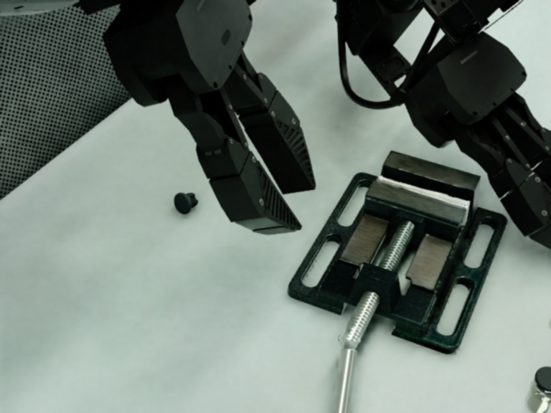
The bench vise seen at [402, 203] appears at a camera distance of 25.5 in.
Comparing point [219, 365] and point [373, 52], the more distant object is point [373, 52].
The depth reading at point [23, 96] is 30.1 in.
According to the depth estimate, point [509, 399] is 22.5 in from the camera.
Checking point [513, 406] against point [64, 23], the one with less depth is point [513, 406].
